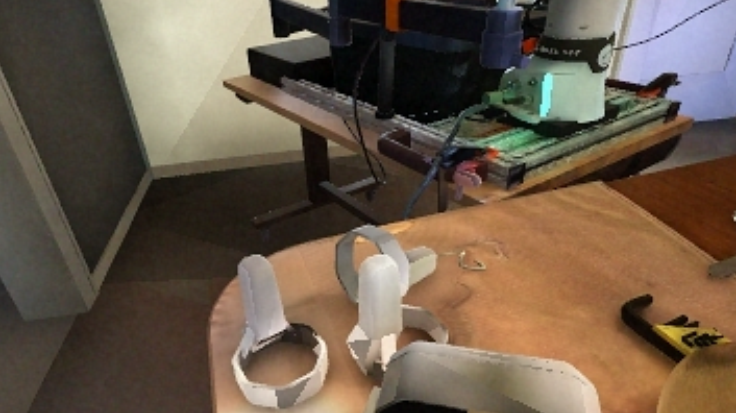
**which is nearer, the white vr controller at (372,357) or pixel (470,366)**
pixel (470,366)

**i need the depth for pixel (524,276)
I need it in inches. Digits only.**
23.7

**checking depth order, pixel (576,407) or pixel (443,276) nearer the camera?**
pixel (576,407)

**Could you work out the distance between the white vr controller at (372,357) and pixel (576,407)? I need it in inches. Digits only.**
7.1

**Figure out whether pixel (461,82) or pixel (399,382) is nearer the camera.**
pixel (399,382)

